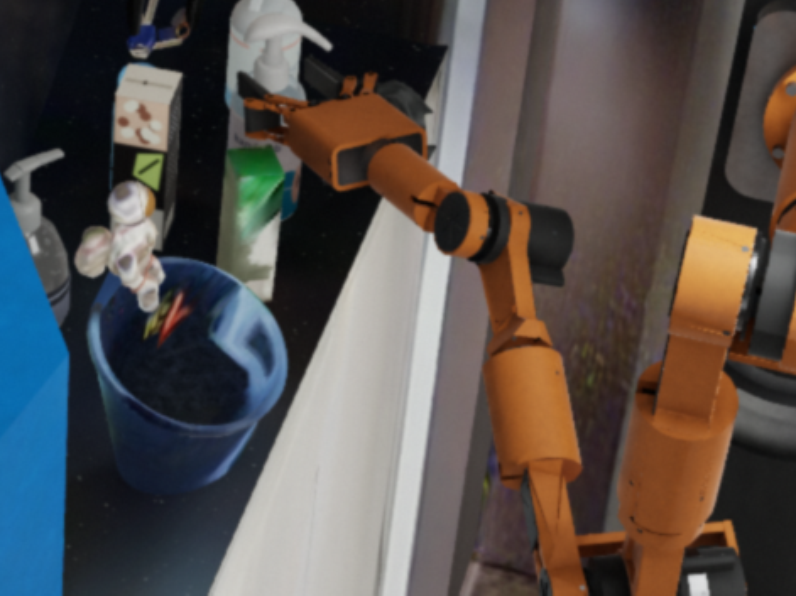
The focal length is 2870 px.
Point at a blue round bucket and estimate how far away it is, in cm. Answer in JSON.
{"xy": [186, 404], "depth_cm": 226.1}
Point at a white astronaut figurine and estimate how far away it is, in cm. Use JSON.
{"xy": [117, 245], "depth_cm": 216.8}
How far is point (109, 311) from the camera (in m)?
2.23
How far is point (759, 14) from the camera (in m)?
1.87
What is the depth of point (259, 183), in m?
2.35
